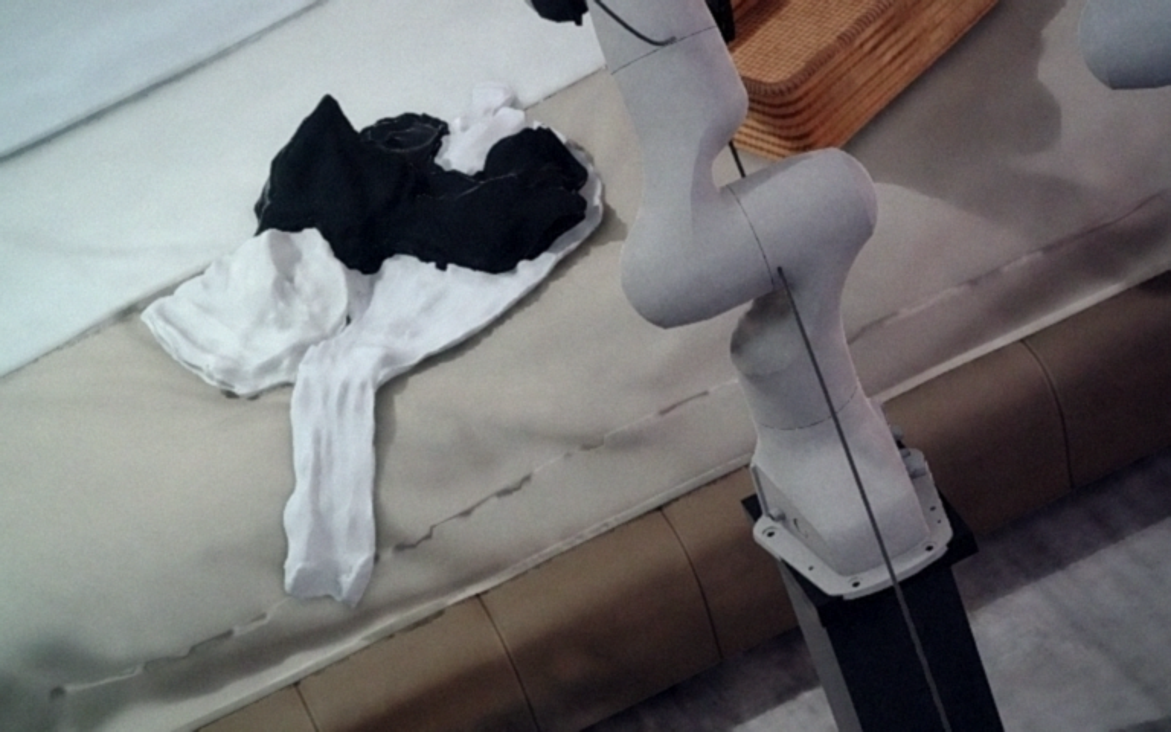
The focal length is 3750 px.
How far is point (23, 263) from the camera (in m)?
4.506
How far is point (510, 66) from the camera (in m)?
4.530
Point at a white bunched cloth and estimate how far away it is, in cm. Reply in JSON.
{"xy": [281, 307], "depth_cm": 421.5}
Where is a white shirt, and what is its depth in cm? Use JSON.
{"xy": [328, 443], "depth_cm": 411.0}
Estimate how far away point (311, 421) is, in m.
4.114
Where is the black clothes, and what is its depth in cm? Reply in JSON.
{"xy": [372, 191], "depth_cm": 426.0}
